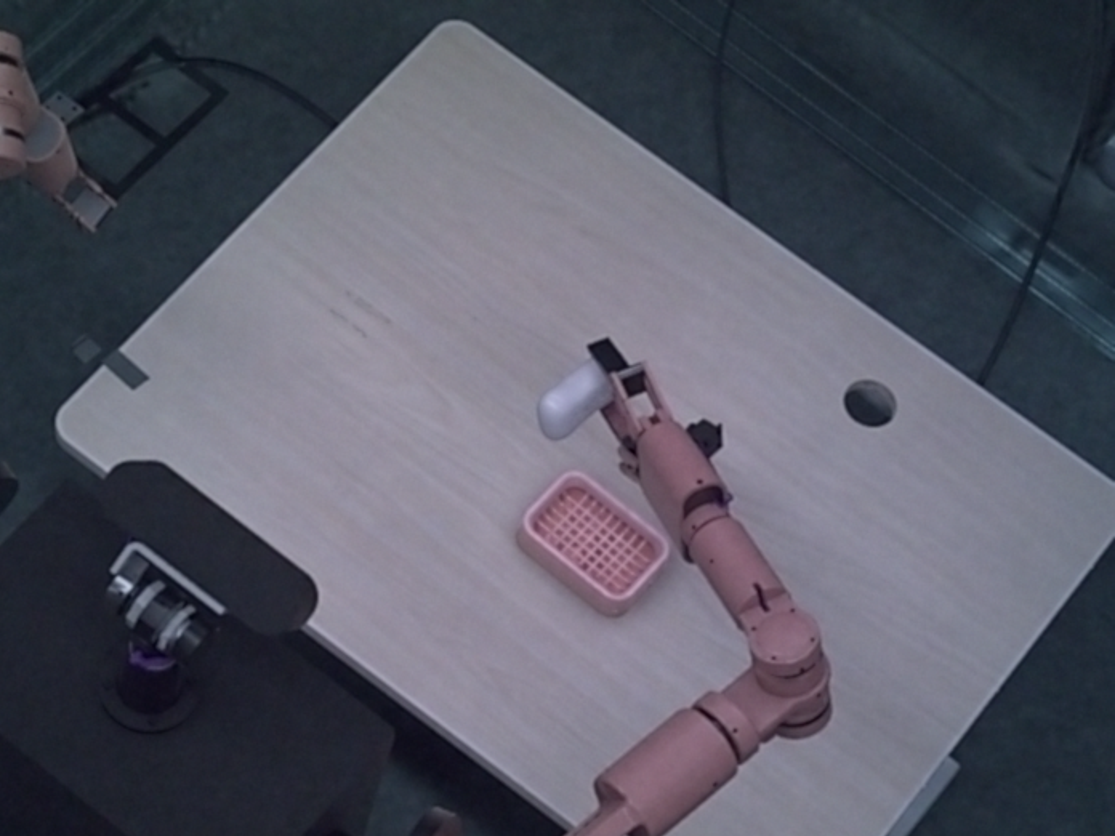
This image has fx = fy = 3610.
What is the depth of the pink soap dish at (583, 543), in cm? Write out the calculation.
Real size ≈ 12.5 cm
Edge pixels: (538, 499), (648, 589)
Size in pixels = √((648 - 538)² + (589 - 499)²) = 142 px
Depth = focal length × real size / size in pixels = 3610 × 12.5 / 142 = 317.8 cm
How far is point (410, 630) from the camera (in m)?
3.128
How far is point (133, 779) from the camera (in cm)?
239.6
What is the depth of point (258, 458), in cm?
318.5
